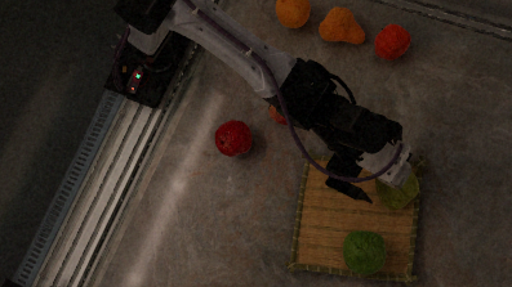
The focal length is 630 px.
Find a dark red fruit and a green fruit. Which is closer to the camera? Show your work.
Dark red fruit: pixel (234, 137), depth ≈ 112.4 cm
Green fruit: pixel (356, 245), depth ≈ 102.1 cm
Compare the depths: 102.1 < 112.4
Closer to the camera: green fruit
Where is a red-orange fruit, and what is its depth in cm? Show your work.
Position in the image: (388, 45)
Endpoints: (377, 55), (404, 29)
Span in the image = √((404 - 377)² + (55 - 29)²) = 37 px
Physical span ≈ 6.6 cm
Distance = focal length · physical span / span in the image = 630 · 6.6 / 37 = 112.4 cm
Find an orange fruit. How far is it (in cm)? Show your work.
Position in the image: (292, 9)
Endpoints: (276, 10), (310, 10)
Span in the image = 310 - 276 = 34 px
Physical span ≈ 6.4 cm
Distance = focal length · physical span / span in the image = 630 · 6.4 / 34 = 118.6 cm
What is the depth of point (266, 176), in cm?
116.2
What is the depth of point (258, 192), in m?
1.158
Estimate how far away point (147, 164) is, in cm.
123.4
